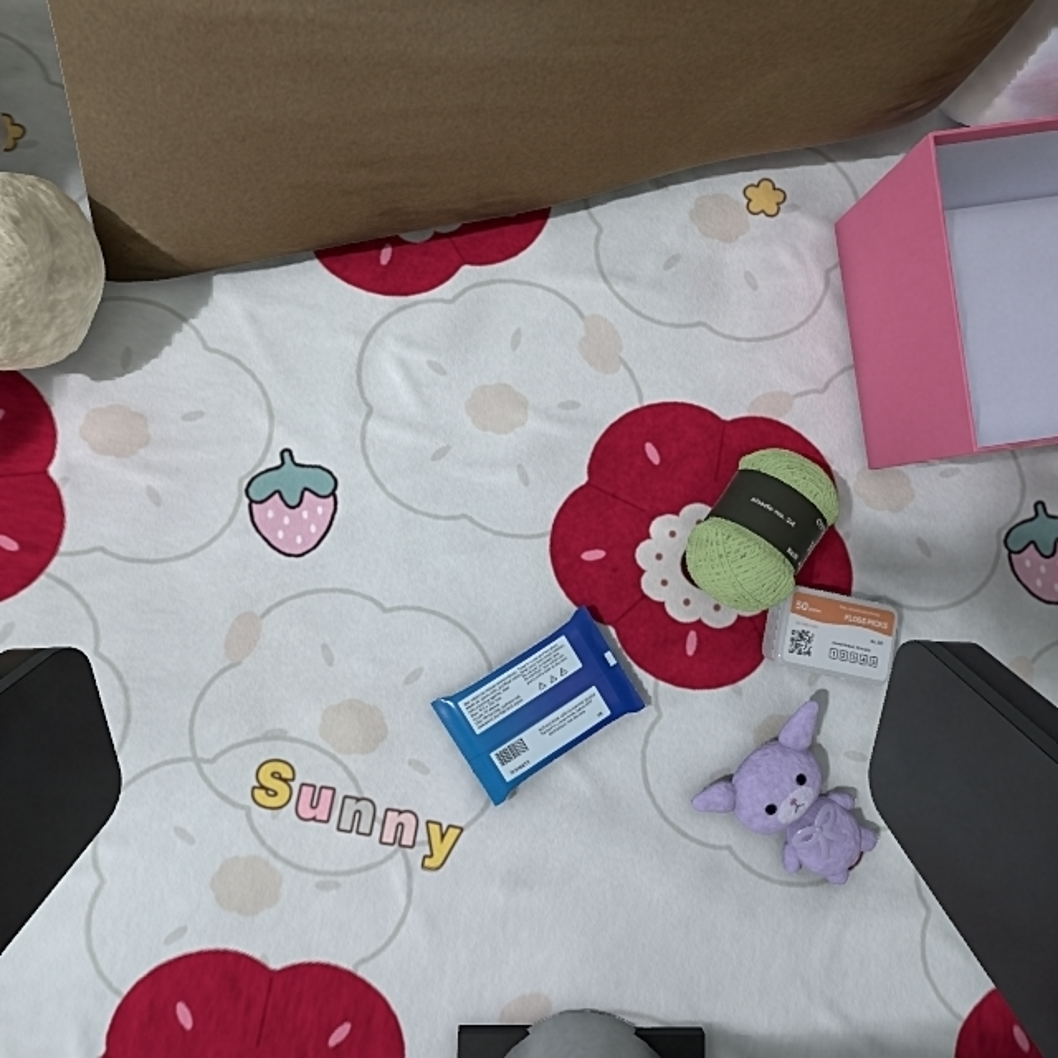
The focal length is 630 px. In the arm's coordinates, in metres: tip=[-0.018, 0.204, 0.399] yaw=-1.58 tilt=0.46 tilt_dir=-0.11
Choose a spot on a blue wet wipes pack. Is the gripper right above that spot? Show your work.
Blue wet wipes pack: at (518, 706)
Spot straight below the gripper: (498, 603)
Gap right in the image ≈ 0.015 m
Gap up in the image ≈ -0.072 m
Image right, in the arm's axes = (cos(yaw), sin(yaw)) = (cos(-1.58), sin(-1.58)) = (-0.009, -1.000)
Image up, in the arm's axes = (-sin(yaw), cos(yaw)) = (1.000, -0.009)
Move = gap right · image right + gap up · image up = 0.015 · (-0.009, -1.000) + (-0.072) · (1.000, -0.009) = (-0.072, -0.014) m
New position = tip + move = (-0.018, 0.204) + (-0.072, -0.014) = (-0.090, 0.190) m
Distance to move = √((-0.072)² + (-0.014)²) = 0.073 m
Lined up (within 0.02 m)? 0.073 ≥ 0.02, so no
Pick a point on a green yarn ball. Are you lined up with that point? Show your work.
Green yarn ball: at (749, 551)
Spot straight below the gripper: (498, 603)
Gap right in the image ≈ 0.166 m
Gap up in the image ≈ 0.035 m
Image right, in the arm's axes = (cos(yaw), sin(yaw)) = (cos(-1.58), sin(-1.58)) = (-0.009, -1.000)
Image up, in the arm's axes = (-sin(yaw), cos(yaw)) = (1.000, -0.009)
Move = gap right · image right + gap up · image up = 0.166 · (-0.009, -1.000) + 0.035 · (1.000, -0.009) = (0.034, -0.166) m
New position = tip + move = (-0.018, 0.204) + (0.034, -0.166) = (0.016, 0.038) m
Distance to move = √(0.034² + (-0.166)²) = 0.169 m
Lined up (within 0.02 m)? 0.169 ≥ 0.02, so no
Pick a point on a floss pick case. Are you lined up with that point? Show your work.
Floss pick case: at (853, 650)
Spot straight below the gripper: (498, 603)
Gap right in the image ≈ 0.253 m
Gap up in the image ≈ -0.034 m
Image right, in the arm's axes = (cos(yaw), sin(yaw)) = (cos(-1.58), sin(-1.58)) = (-0.009, -1.000)
Image up, in the arm's axes = (-sin(yaw), cos(yaw)) = (1.000, -0.009)
Move = gap right · image right + gap up · image up = 0.253 · (-0.009, -1.000) + (-0.034) · (1.000, -0.009) = (-0.036, -0.253) m
New position = tip + move = (-0.018, 0.204) + (-0.036, -0.253) = (-0.054, -0.049) m
Distance to move = √((-0.036)² + (-0.253)²) = 0.256 m
Lined up (within 0.02 m)? 0.256 ≥ 0.02, so no
